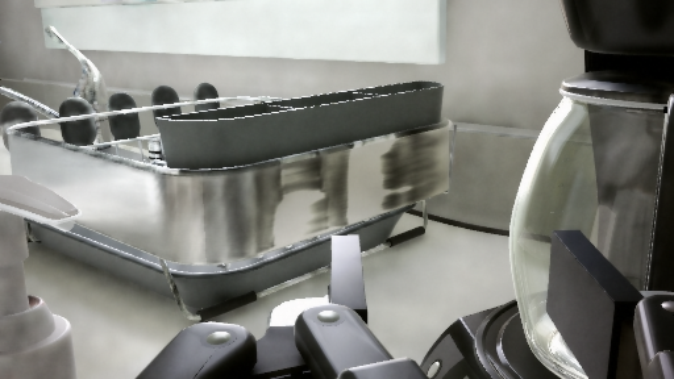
Prompt: Which has more distance from the camera: the faucet handle located at (94, 80) or the dish rack located at (263, 161)?
Response: the faucet handle

Prompt: How far would I have to move to get from the point at (267, 33) to the dish rack located at (263, 161) in a straight line? (in millimetres)
Response: 468 mm

Prompt: checking depth order, the point at (152, 269) or the point at (83, 34) nearer the camera?
Response: the point at (152, 269)

Prompt: Camera distance of the point at (267, 33)? (in millimetres)
Response: 916 mm

Prompt: Camera distance of the point at (440, 26)? (in millimetres)
Response: 735 mm

Prompt: Tell me the distance between the camera and the point at (622, 300). (in millimetres)
Response: 128 mm

Prompt: Depth to the point at (478, 126), please. (in millimetres)
Response: 738 mm

